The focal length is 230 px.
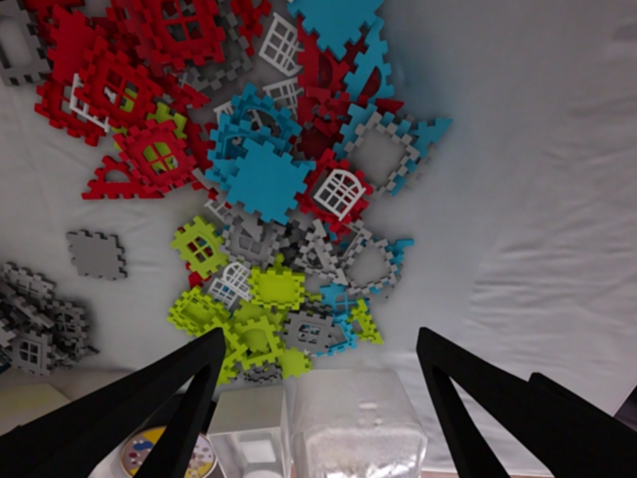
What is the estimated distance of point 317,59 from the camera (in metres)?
0.167

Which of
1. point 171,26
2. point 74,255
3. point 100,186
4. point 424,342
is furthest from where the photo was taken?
point 74,255

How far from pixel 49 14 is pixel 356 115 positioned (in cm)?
23.8

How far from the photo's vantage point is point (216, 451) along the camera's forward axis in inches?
11.05

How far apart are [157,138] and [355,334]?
0.265 metres

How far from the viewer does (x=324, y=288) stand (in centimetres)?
24.7

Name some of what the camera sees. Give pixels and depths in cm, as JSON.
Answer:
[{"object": "red window tile", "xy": [130, 145], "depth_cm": 18.6}, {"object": "red solid tile", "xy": [70, 42], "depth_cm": 16.7}, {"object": "grey gable tile", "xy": [326, 263], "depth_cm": 21.2}, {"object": "white box", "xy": [221, 436], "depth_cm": 29.4}, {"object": "grey window tile", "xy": [294, 342], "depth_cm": 25.3}, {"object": "blue gable tile", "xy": [360, 73], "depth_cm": 17.1}]

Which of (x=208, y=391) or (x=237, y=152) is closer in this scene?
(x=208, y=391)

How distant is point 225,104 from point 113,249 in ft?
0.611

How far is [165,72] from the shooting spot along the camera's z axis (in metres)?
0.182

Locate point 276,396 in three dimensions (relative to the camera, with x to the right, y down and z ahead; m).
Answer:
(-0.052, 0.200, 0.291)

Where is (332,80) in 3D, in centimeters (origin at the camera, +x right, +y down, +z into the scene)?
(1.1, -11.9, 17.1)

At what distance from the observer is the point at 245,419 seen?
10.79 inches

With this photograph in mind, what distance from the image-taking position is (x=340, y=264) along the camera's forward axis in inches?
8.48

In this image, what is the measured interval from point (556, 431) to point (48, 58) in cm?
33.8

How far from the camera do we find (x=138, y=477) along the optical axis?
0.071 m

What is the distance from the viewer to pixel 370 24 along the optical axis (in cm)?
15.9

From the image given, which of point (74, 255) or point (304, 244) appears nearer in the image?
point (304, 244)
